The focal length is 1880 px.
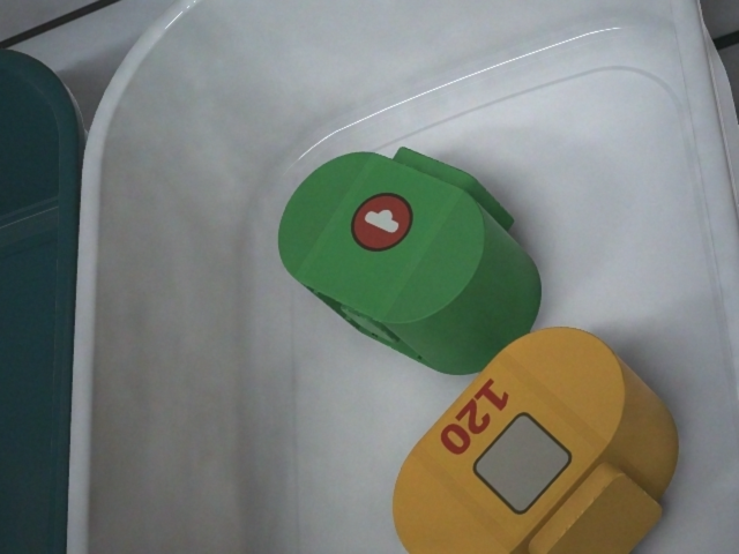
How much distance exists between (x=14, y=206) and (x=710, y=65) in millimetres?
254

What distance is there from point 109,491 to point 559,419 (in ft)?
0.352

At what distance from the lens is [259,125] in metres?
0.519

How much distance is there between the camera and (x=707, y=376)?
0.435m

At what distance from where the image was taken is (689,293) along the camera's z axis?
0.448 metres

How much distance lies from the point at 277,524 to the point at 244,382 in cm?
4.2

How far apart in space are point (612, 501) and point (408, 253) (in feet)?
0.277

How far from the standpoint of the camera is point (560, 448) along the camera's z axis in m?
0.409

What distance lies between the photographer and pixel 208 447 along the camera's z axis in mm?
477

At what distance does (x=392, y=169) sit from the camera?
1.540 ft

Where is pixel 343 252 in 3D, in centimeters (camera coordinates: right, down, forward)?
(-0.6, -0.6, 46.5)

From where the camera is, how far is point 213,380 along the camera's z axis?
489 millimetres

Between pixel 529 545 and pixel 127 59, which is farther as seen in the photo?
pixel 127 59

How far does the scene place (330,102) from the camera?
52.2 cm

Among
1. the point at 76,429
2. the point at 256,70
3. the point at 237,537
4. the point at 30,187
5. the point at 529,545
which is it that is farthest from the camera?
the point at 30,187

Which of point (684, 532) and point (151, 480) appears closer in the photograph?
point (684, 532)

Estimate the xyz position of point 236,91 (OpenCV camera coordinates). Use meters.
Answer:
(-0.036, -0.050, 0.510)
